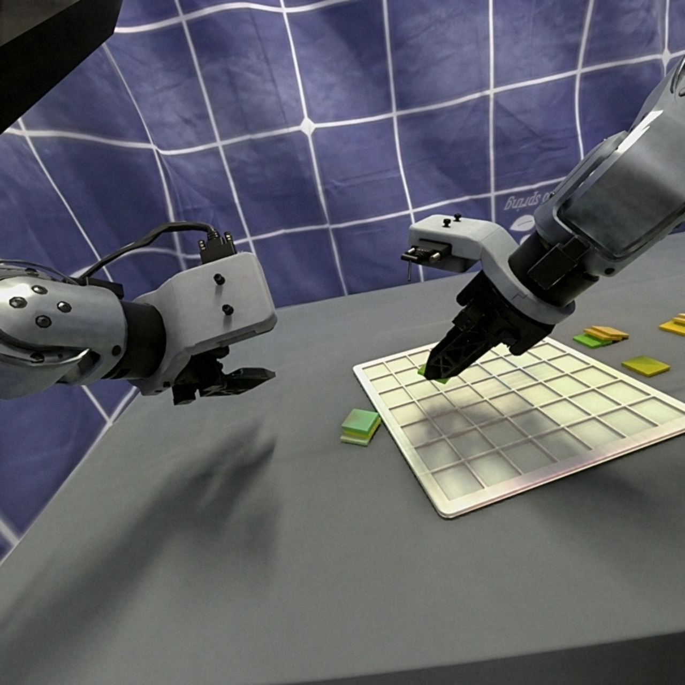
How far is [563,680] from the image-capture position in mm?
188

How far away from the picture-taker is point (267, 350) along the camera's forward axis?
0.545m

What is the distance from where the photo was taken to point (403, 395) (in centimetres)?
37.6

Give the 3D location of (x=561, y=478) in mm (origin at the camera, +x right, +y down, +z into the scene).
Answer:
(156, 97, 258)

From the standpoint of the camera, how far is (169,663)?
0.197 m

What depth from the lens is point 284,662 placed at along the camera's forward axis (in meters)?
0.188

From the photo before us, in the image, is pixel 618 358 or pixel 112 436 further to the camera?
pixel 112 436

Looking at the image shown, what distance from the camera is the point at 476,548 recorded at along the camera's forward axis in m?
0.224

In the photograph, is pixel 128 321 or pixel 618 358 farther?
pixel 618 358

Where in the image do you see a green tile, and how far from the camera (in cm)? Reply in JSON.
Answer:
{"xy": [358, 425], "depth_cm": 32.8}

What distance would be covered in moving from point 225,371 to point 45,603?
0.988ft

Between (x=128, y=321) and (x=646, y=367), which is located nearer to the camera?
(x=128, y=321)

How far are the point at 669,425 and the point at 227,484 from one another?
14.01 inches

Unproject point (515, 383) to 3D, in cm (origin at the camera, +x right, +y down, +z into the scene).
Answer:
(17.2, 4.1, 36.0)

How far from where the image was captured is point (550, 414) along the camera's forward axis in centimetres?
31.2

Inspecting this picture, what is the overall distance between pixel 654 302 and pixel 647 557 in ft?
1.290

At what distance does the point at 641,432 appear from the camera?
27.5 centimetres

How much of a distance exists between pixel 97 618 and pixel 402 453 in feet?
0.766
